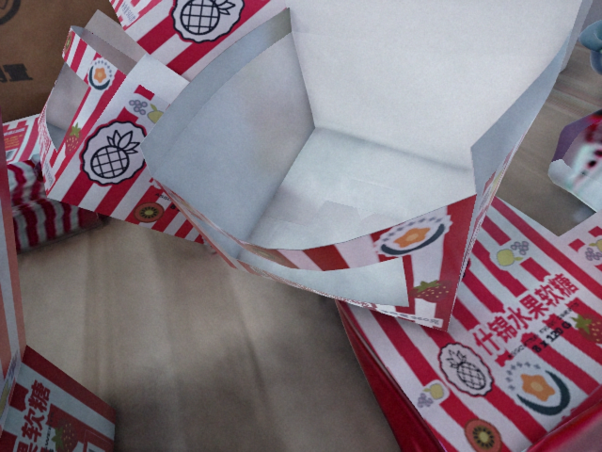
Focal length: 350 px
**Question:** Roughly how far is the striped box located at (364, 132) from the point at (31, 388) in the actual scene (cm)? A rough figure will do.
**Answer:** 38 centimeters.

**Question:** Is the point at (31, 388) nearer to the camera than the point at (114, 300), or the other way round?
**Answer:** The point at (31, 388).

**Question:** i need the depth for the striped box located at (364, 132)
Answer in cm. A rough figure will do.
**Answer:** 42 centimeters.

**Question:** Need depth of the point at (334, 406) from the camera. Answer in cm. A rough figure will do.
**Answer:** 32 centimeters.

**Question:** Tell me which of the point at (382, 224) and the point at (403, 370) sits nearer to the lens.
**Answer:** The point at (403, 370).

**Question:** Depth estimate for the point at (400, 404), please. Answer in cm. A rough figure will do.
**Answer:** 29 centimeters.

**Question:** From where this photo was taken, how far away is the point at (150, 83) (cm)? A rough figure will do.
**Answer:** 32 centimeters.

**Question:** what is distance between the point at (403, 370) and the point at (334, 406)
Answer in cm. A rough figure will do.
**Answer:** 8 centimeters.

